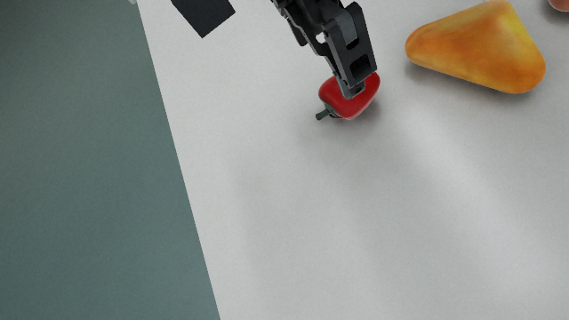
The orange triangular pastry at (487, 34) appears at a camera distance of 295 millimetres.
The scene depth at pixel (162, 248) is 1470 millimetres.
In this photo, of pixel (132, 142) and pixel (423, 255), the one closer to the camera is pixel (423, 255).
Between pixel (424, 180) and pixel (521, 226), the nearer to the camera turns out to be pixel (521, 226).
The estimated depth of pixel (339, 54) from the camera is 199 millimetres.
The camera sees pixel (538, 304) at a depth of 246 millimetres.
The orange triangular pastry at (487, 34) and pixel (132, 142) sit about 1962 millimetres from each other.
